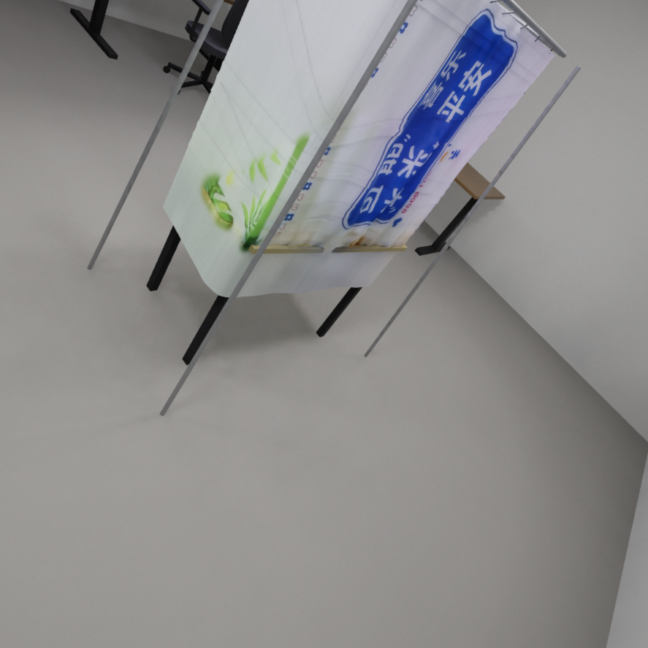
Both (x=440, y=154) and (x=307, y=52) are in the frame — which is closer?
(x=307, y=52)

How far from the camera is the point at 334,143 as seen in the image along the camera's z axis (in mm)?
1559

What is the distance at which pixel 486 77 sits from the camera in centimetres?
174.7

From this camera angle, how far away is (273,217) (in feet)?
5.542

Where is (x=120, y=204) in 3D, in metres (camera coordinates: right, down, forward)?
(-0.853, -0.503, 2.076)

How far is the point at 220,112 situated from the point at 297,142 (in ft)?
1.354

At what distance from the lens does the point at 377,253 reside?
234.8 centimetres

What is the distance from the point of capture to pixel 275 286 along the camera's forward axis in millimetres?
2065

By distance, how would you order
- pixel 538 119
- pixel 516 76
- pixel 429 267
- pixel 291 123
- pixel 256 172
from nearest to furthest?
pixel 291 123, pixel 256 172, pixel 516 76, pixel 538 119, pixel 429 267

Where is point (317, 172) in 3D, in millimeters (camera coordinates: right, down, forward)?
(-22, -502, 1615)

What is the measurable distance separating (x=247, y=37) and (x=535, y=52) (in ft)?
3.401

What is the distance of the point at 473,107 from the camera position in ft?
6.024

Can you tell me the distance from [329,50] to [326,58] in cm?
2.3

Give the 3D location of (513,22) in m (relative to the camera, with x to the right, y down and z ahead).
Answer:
(0.629, -1.003, 1.614)

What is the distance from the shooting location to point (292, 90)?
4.988ft

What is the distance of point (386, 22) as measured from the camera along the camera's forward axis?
1315mm

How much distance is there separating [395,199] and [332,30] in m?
0.790

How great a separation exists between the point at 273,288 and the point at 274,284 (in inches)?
1.24

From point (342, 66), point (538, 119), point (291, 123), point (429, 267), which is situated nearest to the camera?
point (342, 66)

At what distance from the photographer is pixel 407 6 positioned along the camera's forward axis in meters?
1.180

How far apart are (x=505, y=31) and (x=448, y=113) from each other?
1.005 feet

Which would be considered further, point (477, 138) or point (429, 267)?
point (429, 267)

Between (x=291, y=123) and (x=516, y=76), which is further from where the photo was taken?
(x=516, y=76)
